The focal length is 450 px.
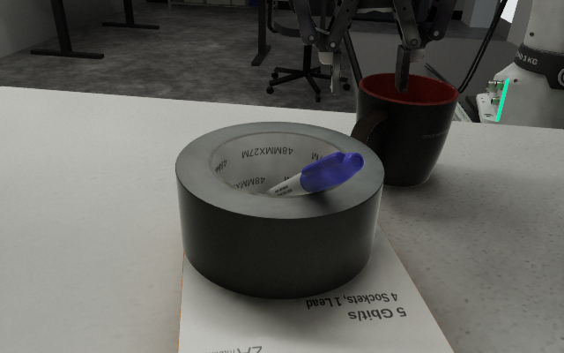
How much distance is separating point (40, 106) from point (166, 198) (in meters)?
0.289

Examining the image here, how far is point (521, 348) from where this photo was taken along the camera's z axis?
0.858 ft

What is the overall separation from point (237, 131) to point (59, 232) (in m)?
0.167

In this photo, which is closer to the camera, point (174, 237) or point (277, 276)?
point (277, 276)

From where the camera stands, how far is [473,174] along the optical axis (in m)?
0.447

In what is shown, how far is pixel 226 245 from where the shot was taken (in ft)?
0.718

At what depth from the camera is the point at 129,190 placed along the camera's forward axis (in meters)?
0.398

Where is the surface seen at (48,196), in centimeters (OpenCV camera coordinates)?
(-20.1, 1.7, 38.5)

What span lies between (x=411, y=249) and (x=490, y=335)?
0.085m

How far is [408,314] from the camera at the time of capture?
0.224 metres

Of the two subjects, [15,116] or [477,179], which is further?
[15,116]

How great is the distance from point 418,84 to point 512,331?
250 mm

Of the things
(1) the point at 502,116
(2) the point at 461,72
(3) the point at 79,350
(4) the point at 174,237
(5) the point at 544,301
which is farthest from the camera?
(2) the point at 461,72

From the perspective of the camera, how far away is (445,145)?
505 millimetres

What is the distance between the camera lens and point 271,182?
1.001ft

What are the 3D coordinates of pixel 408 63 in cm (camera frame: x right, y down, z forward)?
(10.9, -9.8, 38.7)

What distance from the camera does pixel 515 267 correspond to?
324 millimetres

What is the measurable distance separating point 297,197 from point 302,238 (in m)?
0.022

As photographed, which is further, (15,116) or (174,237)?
(15,116)

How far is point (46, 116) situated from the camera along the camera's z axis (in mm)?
535

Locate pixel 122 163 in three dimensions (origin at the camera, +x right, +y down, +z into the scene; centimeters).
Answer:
(-15.6, -1.3, 44.0)

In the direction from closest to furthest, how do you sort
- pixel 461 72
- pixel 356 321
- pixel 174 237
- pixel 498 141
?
pixel 356 321 → pixel 174 237 → pixel 498 141 → pixel 461 72
